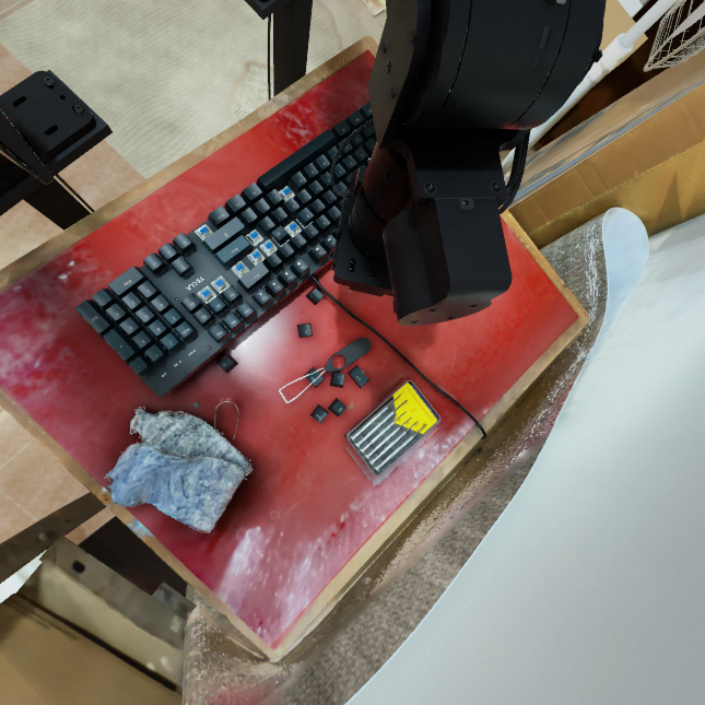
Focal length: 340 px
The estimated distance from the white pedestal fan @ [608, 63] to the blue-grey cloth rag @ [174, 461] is 1160 mm.
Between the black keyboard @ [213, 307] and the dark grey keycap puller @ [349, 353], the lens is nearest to the black keyboard.
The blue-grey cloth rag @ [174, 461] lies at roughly 342 mm from the camera.
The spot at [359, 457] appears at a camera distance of 434 mm.
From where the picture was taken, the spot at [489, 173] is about 180 mm away.
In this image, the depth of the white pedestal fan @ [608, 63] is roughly 785 mm.
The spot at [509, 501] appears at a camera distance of 379 mm.
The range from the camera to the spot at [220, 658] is 363 mm.
